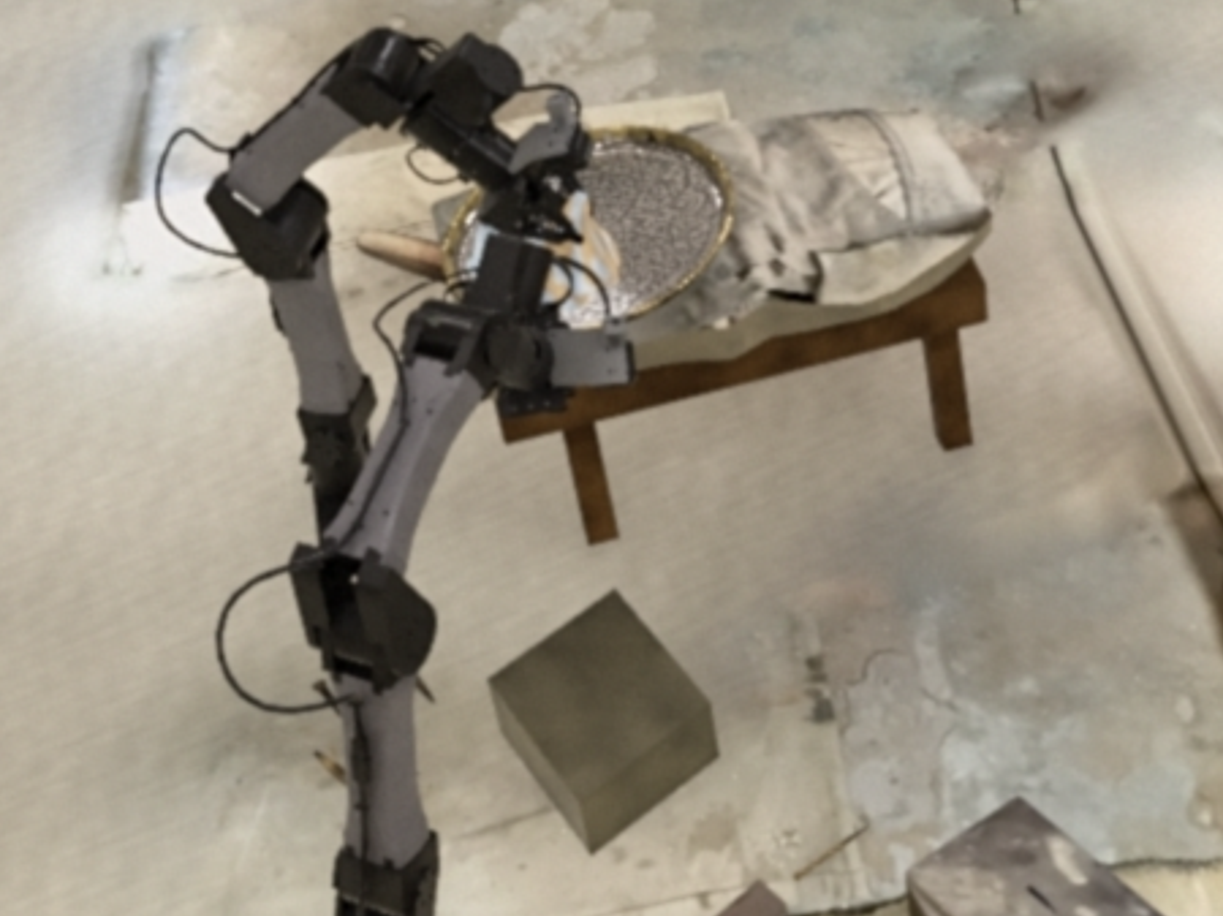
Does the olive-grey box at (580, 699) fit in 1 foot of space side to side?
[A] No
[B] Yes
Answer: [B]
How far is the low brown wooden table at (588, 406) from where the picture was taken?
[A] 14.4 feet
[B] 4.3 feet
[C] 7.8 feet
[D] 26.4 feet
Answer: [C]
